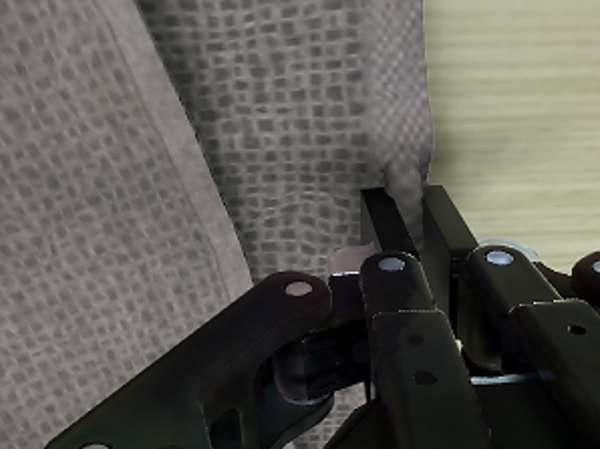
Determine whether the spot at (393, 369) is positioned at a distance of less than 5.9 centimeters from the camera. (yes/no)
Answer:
no
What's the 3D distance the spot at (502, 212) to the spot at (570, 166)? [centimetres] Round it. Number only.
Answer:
2
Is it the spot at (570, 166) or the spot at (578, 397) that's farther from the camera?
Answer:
spot at (570, 166)
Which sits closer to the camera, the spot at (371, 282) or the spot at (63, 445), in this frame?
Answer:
spot at (63, 445)
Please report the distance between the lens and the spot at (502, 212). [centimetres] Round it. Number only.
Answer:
20
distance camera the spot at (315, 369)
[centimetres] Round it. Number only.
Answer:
12
